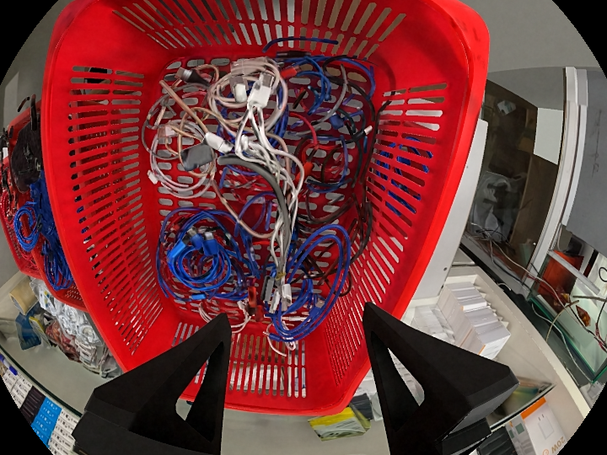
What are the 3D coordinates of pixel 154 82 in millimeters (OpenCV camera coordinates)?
(-161, -158, 182)

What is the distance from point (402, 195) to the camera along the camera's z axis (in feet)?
0.508

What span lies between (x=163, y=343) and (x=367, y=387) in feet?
1.184

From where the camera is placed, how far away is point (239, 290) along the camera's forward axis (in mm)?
280

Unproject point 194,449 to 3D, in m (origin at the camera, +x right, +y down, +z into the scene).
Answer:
(-0.038, 0.076, 0.047)

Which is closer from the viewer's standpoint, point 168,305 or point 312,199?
point 312,199

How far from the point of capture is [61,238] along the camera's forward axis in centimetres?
11.3

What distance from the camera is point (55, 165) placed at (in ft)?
0.308

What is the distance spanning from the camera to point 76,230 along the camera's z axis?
126 millimetres

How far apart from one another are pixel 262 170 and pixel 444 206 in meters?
0.127

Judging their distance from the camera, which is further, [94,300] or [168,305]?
[168,305]

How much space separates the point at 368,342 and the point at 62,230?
0.736 ft

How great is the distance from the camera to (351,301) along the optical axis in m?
0.223

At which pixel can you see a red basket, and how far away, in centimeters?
[412, 51], 11.7 centimeters

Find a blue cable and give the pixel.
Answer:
(206, 244)

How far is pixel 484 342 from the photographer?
12.28 inches

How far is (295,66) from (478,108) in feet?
0.456

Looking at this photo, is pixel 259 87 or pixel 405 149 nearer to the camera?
pixel 259 87

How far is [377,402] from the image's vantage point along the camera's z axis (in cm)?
39.8
